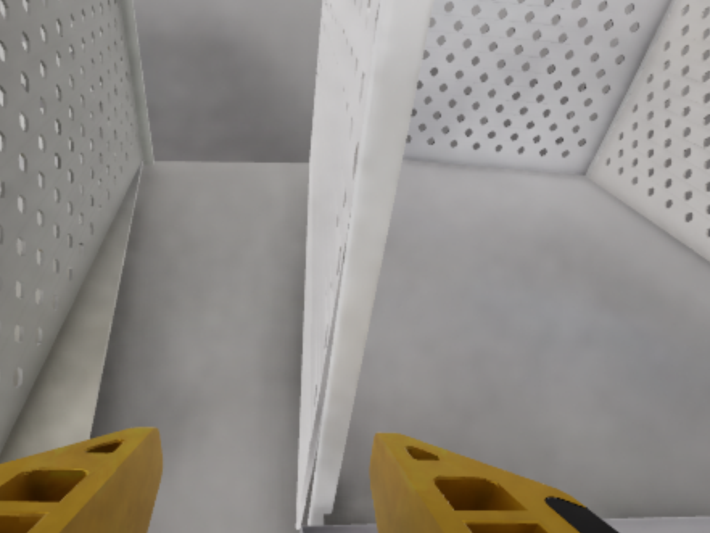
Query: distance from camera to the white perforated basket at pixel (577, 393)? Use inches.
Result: 8.2 inches.
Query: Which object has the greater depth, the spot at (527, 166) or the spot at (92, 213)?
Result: That would be the spot at (527, 166).
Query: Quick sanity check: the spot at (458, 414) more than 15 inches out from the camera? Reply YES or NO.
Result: NO.
